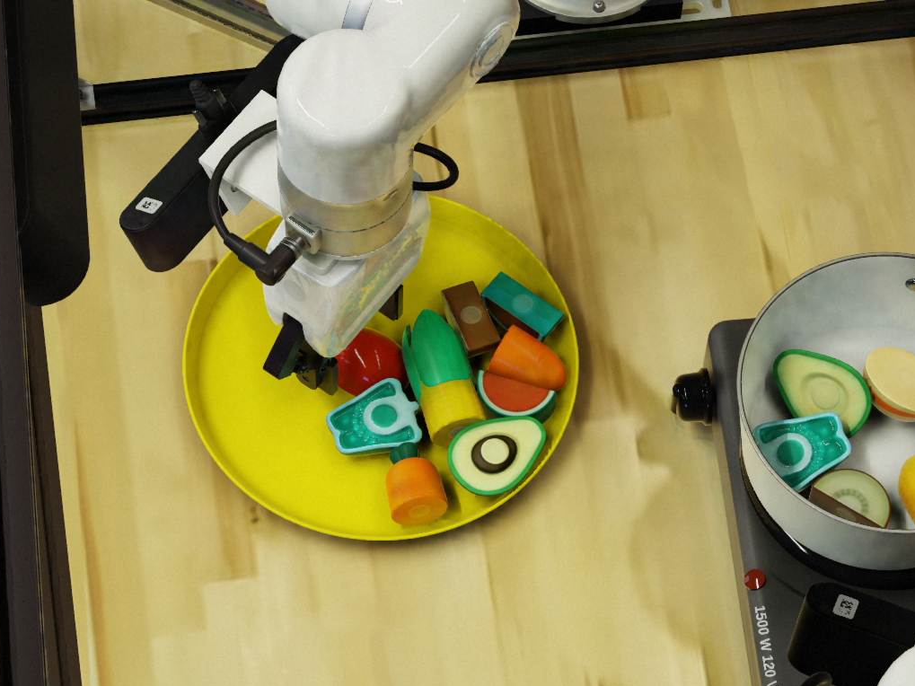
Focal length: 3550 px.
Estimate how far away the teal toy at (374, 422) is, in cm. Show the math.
Actual size: about 5.7 cm
Edges: (335, 440), (417, 404)
Apparent size = sqrt((417 - 335)^2 + (440 - 404)^2) = 90 px
Distance = focal length * actual size / apparent size = 3550 * 5.7 / 90 = 224.8 cm
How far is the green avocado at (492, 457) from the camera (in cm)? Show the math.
Actual size: about 6.0 cm
Edges: (449, 466), (542, 447)
Apparent size = sqrt((542 - 449)^2 + (466 - 447)^2) = 95 px
Distance = focal length * actual size / apparent size = 3550 * 6.0 / 95 = 224.2 cm
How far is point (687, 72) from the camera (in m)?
2.359
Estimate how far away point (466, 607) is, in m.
2.185
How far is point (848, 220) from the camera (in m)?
2.308
